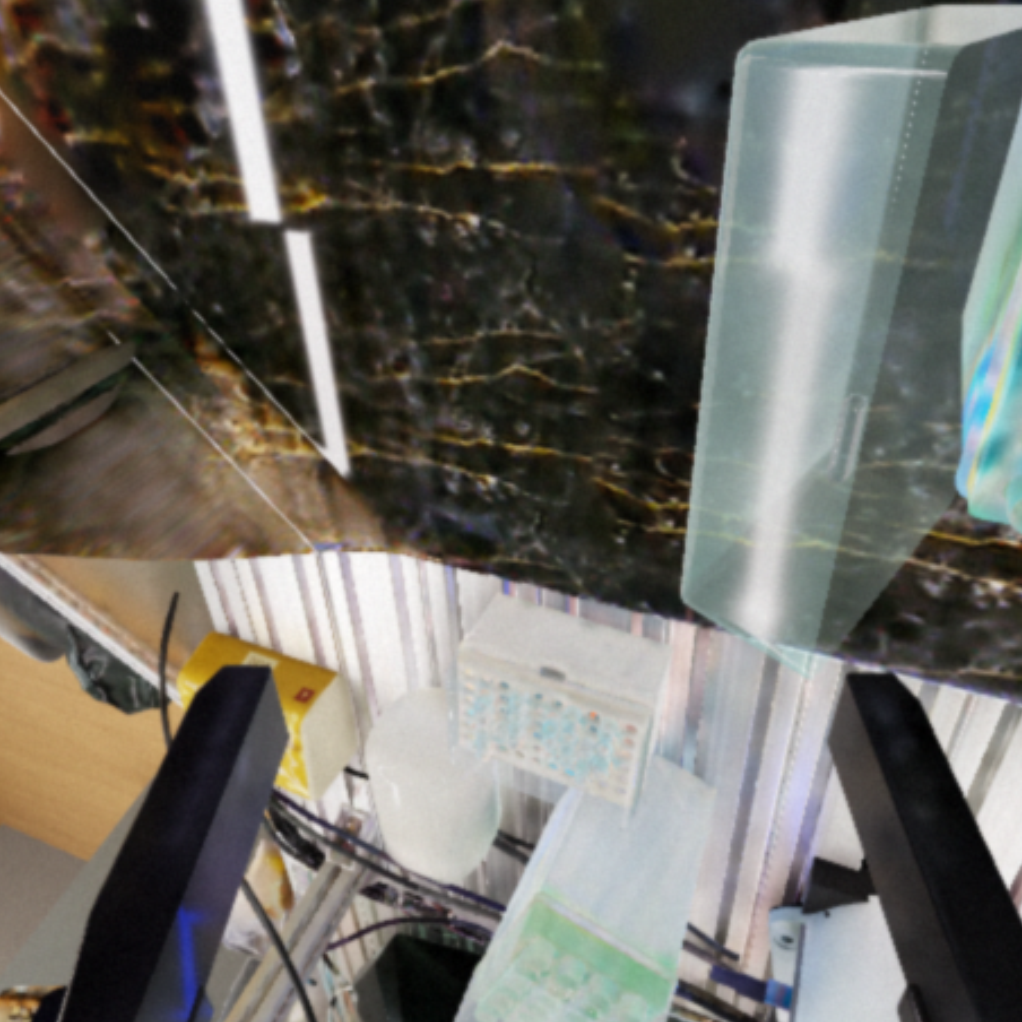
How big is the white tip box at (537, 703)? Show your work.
Actual span ~ 12.1 cm
Edges: (445, 675), (655, 740)
Apparent span = sqrt((655 - 445)**2 + (740 - 675)**2) = 220 px
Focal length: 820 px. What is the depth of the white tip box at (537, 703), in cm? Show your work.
Distance from the camera = focal length * actual span / apparent span = 820 * 12.1 / 220 = 45.1 cm
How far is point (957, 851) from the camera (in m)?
0.096
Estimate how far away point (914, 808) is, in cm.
10.1
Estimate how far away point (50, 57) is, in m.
0.423
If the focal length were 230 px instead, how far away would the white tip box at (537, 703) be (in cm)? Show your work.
Distance from the camera = focal length * actual span / apparent span = 230 * 12.1 / 220 = 12.7 cm
